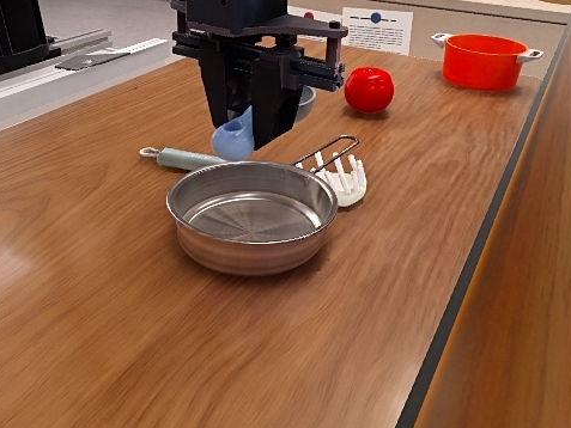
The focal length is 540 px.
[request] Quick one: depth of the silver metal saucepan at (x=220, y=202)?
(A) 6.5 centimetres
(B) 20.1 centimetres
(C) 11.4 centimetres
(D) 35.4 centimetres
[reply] (D) 35.4 centimetres
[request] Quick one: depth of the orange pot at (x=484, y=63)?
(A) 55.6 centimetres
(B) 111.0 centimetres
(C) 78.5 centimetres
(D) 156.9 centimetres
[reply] (A) 55.6 centimetres
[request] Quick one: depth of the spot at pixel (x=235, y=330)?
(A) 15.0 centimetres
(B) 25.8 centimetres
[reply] (B) 25.8 centimetres
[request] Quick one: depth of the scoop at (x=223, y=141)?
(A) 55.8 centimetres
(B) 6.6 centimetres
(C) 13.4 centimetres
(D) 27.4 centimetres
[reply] (D) 27.4 centimetres
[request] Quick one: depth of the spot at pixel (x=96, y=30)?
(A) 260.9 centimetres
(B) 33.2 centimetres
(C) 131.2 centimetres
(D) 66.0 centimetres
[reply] (D) 66.0 centimetres
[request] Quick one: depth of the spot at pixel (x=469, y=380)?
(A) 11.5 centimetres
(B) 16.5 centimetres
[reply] (A) 11.5 centimetres
